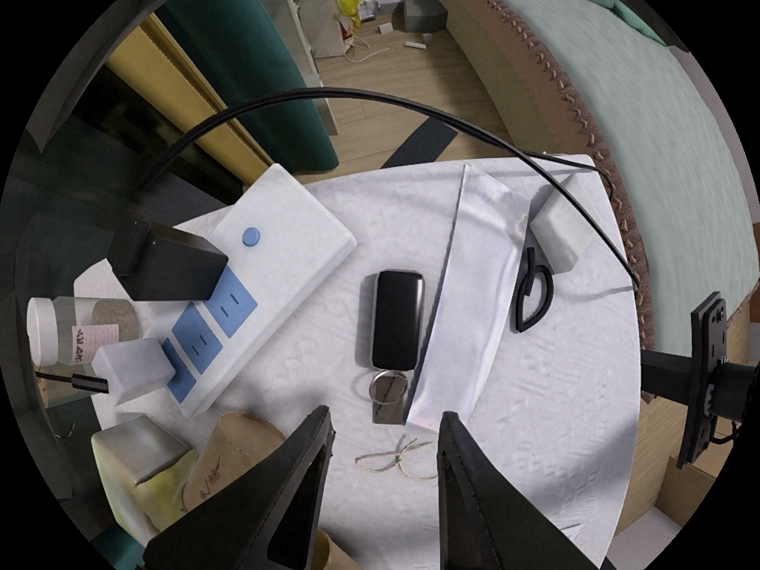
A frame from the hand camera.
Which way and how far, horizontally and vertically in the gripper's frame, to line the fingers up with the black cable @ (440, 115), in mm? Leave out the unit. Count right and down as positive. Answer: 21, -110
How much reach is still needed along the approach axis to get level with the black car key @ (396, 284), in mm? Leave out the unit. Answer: 77
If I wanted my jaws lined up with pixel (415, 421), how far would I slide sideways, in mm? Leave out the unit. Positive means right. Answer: 18
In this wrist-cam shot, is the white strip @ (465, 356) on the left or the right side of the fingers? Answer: right
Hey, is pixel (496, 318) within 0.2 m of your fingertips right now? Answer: yep
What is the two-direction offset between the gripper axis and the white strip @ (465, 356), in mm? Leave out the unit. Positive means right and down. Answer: 48, 24
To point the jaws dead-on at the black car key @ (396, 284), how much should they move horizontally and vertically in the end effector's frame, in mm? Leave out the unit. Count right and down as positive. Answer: 2, -20
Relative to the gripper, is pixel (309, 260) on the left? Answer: yep
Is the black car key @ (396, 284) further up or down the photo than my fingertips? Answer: up
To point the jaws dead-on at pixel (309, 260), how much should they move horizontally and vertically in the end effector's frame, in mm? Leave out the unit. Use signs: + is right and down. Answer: -46, -35
